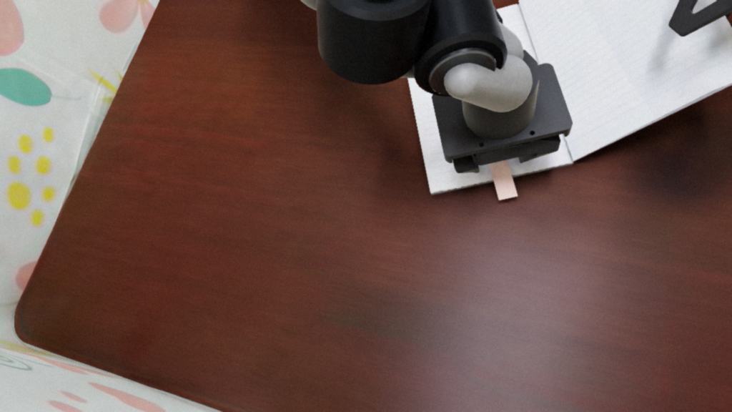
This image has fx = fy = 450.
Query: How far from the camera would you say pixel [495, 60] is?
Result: 274mm
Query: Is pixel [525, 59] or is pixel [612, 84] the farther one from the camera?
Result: Pixel [612, 84]
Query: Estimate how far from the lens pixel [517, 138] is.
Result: 357mm
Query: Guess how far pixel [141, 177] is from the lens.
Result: 591mm
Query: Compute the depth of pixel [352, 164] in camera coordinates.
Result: 515mm
